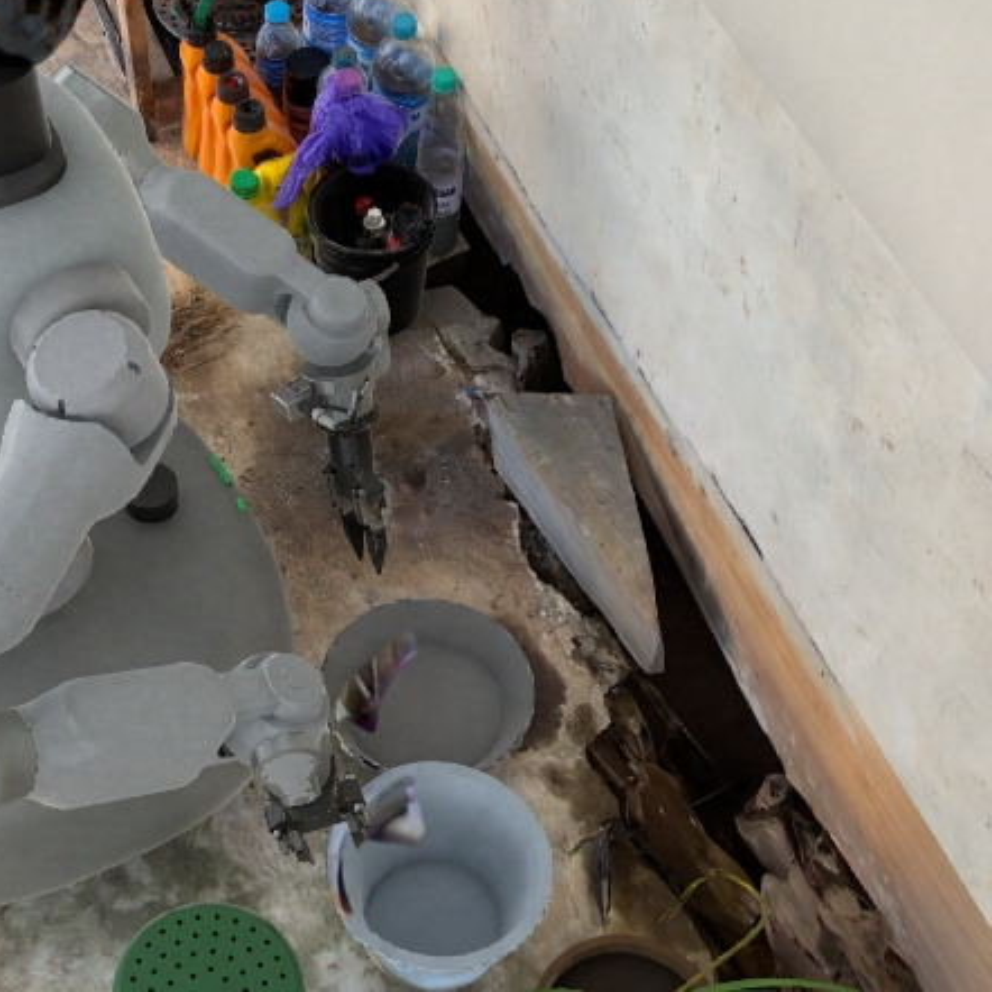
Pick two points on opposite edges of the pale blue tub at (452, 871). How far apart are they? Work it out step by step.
True span ~ 22.7 cm
Edges: (368, 781), (507, 954)
Span in pixels = sqrt((507 - 368)**2 + (954 - 781)**2) = 222 px
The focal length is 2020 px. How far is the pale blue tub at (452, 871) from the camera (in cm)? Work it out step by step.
Distance from the camera = focal length * true span / span in pixels = 2020 * 22.7 / 222 = 206.5 cm
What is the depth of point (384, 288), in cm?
254.6
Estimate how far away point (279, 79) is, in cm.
275.4
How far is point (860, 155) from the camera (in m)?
1.667
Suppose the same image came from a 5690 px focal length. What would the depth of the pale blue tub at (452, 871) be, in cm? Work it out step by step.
Distance from the camera = focal length * true span / span in pixels = 5690 * 22.7 / 222 = 581.8 cm
